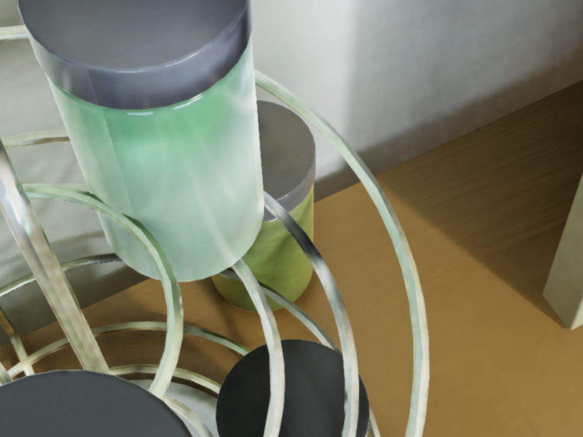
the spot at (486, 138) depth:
44.3cm
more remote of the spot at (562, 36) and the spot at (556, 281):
The spot at (562, 36)
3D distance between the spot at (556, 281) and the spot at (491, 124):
9.3cm
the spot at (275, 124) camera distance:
34.1cm
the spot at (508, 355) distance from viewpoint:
39.0cm
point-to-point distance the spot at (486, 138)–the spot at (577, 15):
7.1cm
